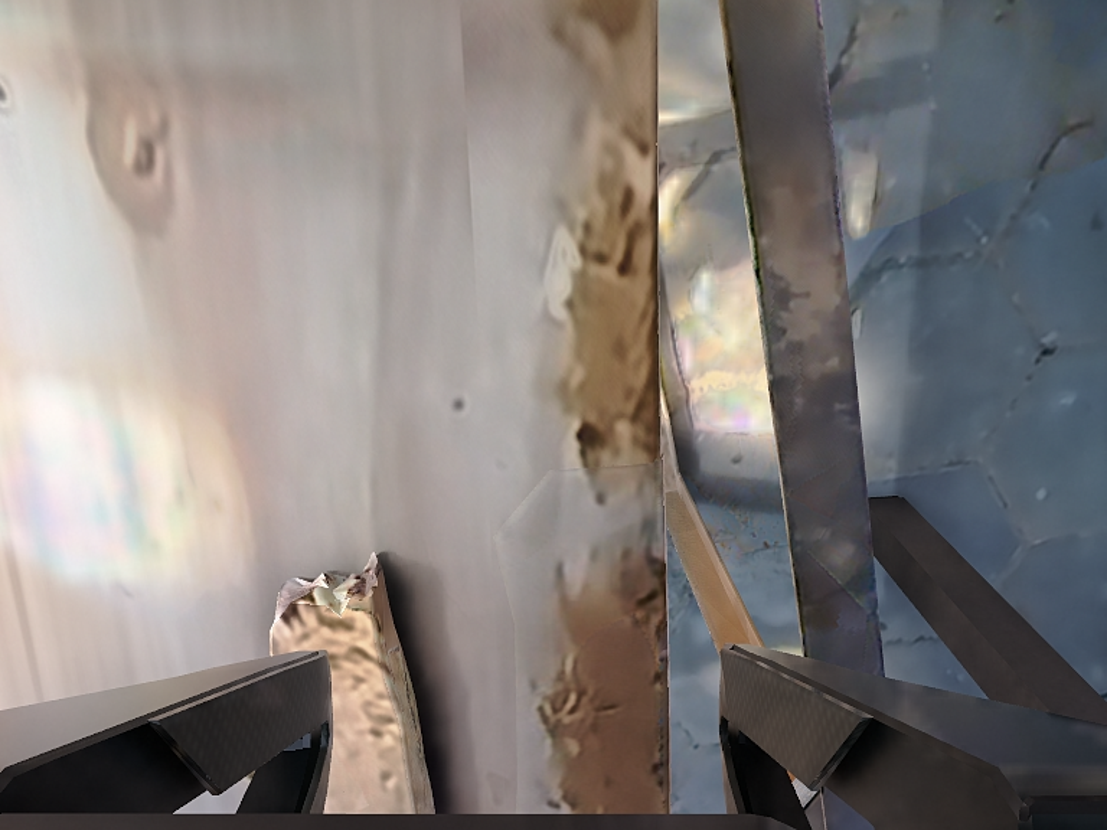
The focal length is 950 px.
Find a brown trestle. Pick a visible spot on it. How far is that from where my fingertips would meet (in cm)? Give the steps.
Where the fingertips would meet: at (530, 702), depth ~ 13.5 cm
Brown trestle: at (823, 477), depth ~ 34.1 cm
Forward = object depth - fingertip depth = 34.1 - 13.5 = 20.6 cm
Right of the fingertips ~ 10.0 cm
Down from the fingertips ~ -1.8 cm
Straight-line distance = sqrt(forward**2 + right**2 + down**2) = sqrt(20.6**2 + 10.0**2 + (-1.8)**2) = 23.0 cm
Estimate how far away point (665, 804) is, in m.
0.21
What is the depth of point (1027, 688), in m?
0.66
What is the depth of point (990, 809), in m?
0.06
